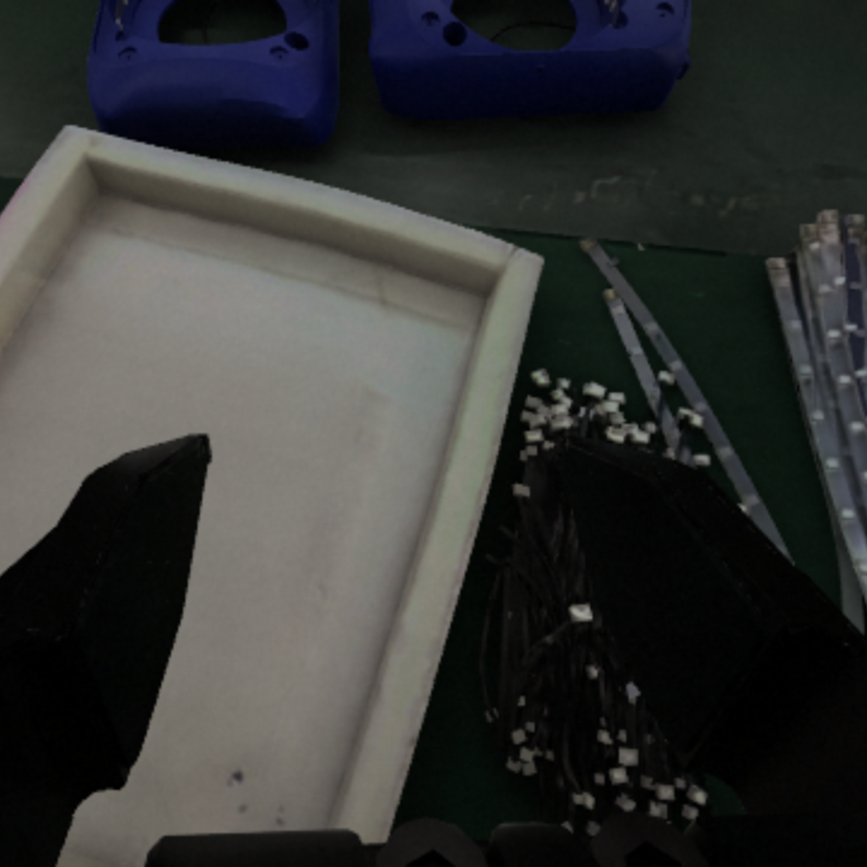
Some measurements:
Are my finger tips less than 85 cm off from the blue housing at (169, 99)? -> Yes
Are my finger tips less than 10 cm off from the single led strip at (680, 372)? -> No
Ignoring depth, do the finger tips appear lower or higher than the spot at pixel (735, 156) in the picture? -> Lower
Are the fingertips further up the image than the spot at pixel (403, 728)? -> Yes
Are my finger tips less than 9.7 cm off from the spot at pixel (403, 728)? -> No
